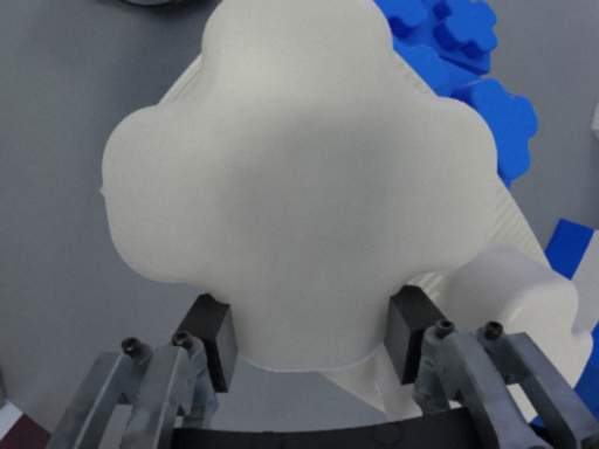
- Is the surface at (241, 5) less than 30mm from the camera? (Y/N)
= N.
- How much farther than the surface at (484, 311) is the surface at (96, 8) from the camera, in millimetres? Number only.
= 432
- Compute the depth of the surface at (451, 128) in camera coordinates. Use millimetres. Number only.
= 79
- From this vantage point, how far off is the surface at (404, 246), in millimetres? Number only.
= 87
- Find the depth of the surface at (399, 343). Use millimetres. Number only.
= 81
- i need the depth for the surface at (569, 171)
Use millimetres. Number only.
= 661
